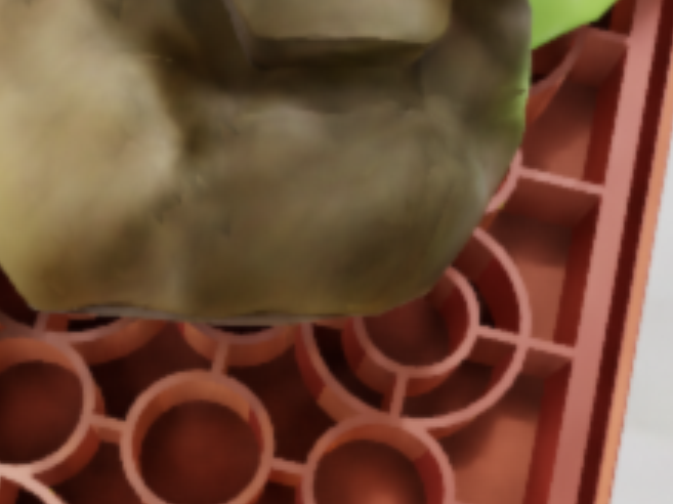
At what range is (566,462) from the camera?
20.6cm

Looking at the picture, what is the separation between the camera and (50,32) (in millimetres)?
181

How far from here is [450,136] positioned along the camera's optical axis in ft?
0.545

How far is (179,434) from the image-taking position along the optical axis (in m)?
0.217

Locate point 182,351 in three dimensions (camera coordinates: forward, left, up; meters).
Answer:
(0.223, 0.033, -0.022)

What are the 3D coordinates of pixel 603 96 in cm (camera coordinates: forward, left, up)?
(24.7, -6.0, 3.4)

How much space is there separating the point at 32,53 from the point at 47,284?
43mm

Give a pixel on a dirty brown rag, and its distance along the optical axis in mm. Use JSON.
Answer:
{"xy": [256, 96], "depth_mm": 174}

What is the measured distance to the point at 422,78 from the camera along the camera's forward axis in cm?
17.6

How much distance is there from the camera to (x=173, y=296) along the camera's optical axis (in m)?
0.156

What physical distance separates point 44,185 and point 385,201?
0.178 feet

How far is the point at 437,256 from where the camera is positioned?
164mm

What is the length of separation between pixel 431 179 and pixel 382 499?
3.38 inches

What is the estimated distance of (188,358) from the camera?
22.2 centimetres
